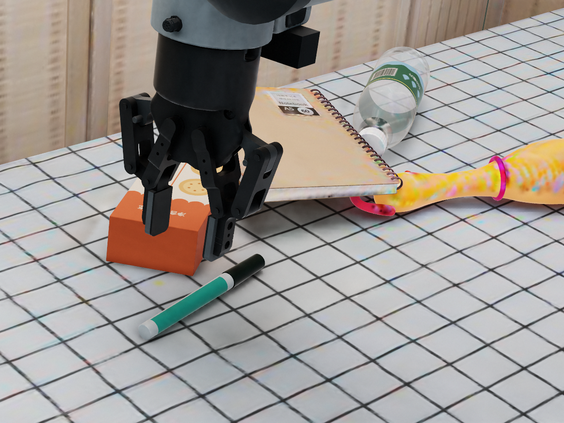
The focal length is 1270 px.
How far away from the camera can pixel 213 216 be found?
36.97 inches

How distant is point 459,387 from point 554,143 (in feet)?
1.151

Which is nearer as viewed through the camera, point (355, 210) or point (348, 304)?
point (348, 304)

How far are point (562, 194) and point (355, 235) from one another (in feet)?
0.706

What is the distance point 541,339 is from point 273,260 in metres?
0.240

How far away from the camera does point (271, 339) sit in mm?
1007

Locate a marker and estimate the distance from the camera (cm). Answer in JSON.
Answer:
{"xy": [148, 325], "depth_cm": 98.5}

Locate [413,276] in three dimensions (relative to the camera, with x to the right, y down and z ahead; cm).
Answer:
(11.5, 5.7, 111.2)

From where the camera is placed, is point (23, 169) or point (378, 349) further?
point (23, 169)

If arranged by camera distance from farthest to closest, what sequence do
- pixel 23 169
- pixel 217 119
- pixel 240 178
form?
pixel 23 169
pixel 240 178
pixel 217 119

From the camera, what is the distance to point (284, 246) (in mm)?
1136

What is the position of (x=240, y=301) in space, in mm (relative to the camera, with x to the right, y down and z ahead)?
(-34, 75, 1052)

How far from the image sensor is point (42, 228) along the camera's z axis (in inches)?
44.25

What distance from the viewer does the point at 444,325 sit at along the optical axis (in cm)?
104.8

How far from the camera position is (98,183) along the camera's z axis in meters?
1.208

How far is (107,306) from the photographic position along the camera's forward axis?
1026 millimetres

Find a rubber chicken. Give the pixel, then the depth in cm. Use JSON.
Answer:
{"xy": [542, 179], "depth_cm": 121.7}

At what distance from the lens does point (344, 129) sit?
1.255 meters

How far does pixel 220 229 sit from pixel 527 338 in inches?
11.09

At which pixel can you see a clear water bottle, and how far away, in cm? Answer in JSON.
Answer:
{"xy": [385, 94], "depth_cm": 130.3}
